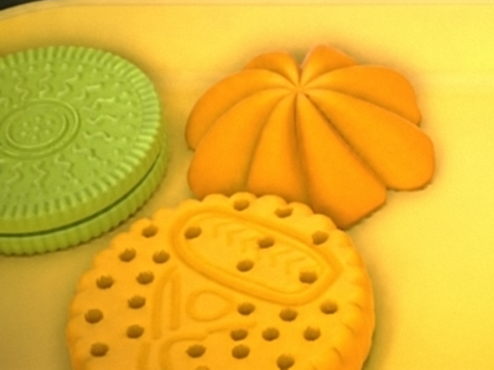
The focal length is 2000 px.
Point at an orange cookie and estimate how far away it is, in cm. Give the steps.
Position in the image: (263, 141)
Opposite edges: (192, 107), (435, 159)
Size in the image = √((435 - 192)² + (159 - 107)²) = 249 px
Physical size ≈ 4.6 cm
Depth = focal length × physical size / size in the image = 2000 × 4.6 / 249 = 36.9 cm
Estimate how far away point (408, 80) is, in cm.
36.8
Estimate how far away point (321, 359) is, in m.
0.31
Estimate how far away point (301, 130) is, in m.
0.35
